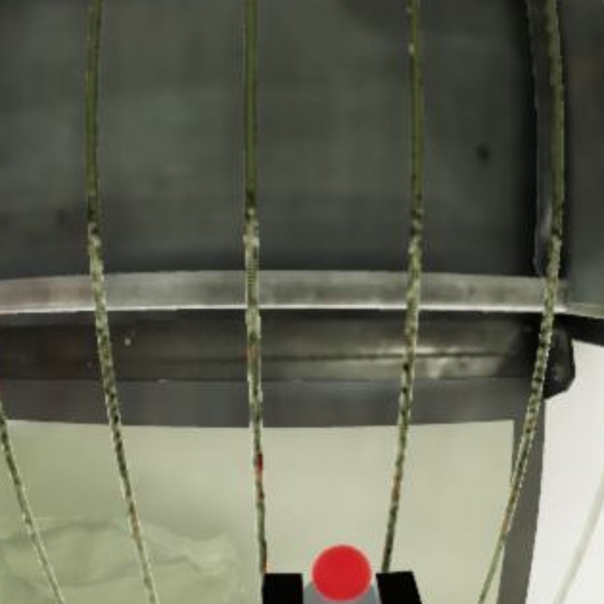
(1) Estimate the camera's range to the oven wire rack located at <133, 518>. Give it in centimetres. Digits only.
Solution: 7.5
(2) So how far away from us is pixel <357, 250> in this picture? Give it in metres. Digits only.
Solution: 0.128
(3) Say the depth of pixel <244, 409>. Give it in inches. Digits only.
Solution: 5.0
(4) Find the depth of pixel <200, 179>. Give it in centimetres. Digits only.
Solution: 12.3
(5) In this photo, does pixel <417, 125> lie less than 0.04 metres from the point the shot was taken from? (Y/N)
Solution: N
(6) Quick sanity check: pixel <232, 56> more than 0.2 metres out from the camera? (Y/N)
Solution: N
